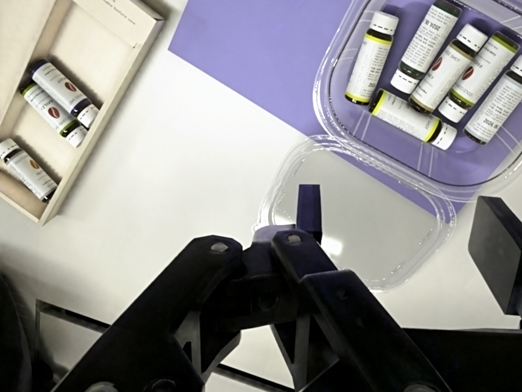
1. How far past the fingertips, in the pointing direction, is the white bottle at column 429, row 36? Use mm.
262 mm
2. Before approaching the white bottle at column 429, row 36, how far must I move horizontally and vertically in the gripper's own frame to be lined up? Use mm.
65 mm to the right / 34 mm up
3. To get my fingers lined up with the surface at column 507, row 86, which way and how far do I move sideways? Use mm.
131 mm to the right
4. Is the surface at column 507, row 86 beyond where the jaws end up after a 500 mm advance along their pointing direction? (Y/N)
N
